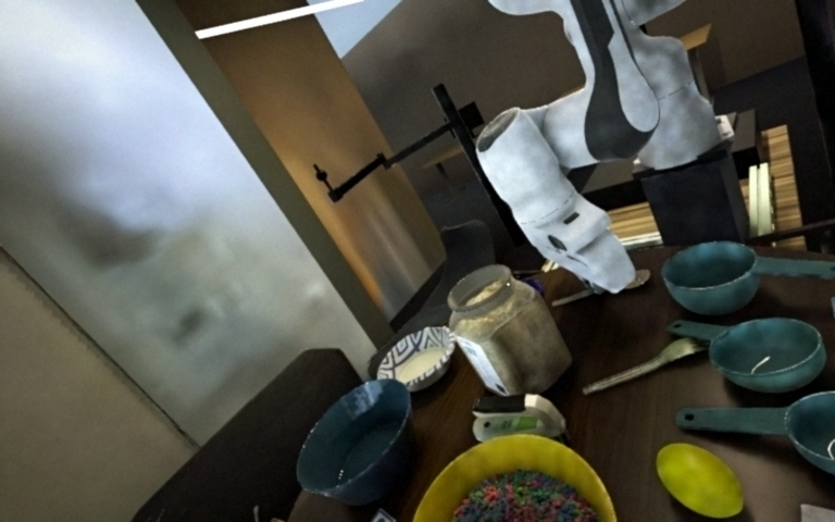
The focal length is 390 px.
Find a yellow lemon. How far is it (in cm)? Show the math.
Pixel: (702, 480)
Edge pixels: (684, 504), (716, 456)
Size in pixels = √((716 − 684)² + (504 − 456)²) = 58 px
Real size ≈ 4.4 cm
Distance from the camera = focal length × real size / size in pixels = 390 × 4.4 / 58 = 29.6 cm
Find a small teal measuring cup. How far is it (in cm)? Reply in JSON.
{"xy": [807, 426], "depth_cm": 30.8}
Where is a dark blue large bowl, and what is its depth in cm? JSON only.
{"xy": [375, 423], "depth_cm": 59.8}
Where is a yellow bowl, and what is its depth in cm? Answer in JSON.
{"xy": [455, 488], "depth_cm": 38.2}
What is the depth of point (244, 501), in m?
1.437
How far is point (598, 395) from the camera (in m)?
0.447
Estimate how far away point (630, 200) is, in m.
1.298
